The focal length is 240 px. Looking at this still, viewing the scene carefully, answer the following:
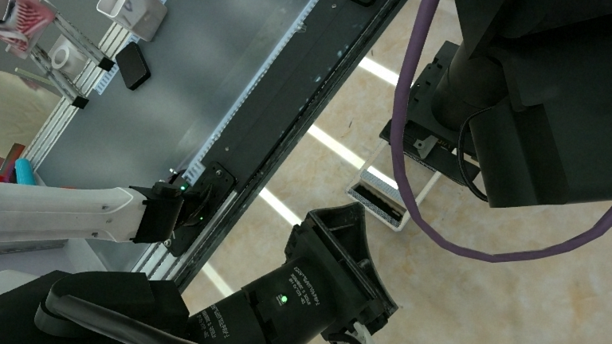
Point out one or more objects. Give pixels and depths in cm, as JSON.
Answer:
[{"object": "black rectangular block", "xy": [135, 61], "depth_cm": 58.0}, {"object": "black card", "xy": [380, 202], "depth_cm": 36.4}]

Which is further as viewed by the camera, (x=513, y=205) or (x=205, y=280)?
(x=205, y=280)

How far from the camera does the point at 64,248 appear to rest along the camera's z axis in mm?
576

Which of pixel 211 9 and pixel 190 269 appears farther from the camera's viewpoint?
pixel 211 9

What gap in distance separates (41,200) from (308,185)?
1.092 feet

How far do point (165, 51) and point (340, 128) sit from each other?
1.579ft

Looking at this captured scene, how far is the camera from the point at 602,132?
0.10 meters

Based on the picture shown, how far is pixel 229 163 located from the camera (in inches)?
18.93

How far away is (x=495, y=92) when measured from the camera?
14.6 centimetres

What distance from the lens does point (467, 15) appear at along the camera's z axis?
4.47 inches

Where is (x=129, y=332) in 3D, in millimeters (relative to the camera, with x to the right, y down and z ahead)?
(-54, 49, 73)

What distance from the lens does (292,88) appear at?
1.527ft

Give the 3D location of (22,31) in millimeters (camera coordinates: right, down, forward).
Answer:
(-755, -375, 632)

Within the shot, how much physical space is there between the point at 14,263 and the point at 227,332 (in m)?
0.66

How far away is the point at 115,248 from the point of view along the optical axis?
53.3 centimetres

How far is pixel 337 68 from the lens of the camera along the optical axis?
46.7cm

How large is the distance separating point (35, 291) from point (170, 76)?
564mm

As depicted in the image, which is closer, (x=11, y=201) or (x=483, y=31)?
(x=483, y=31)
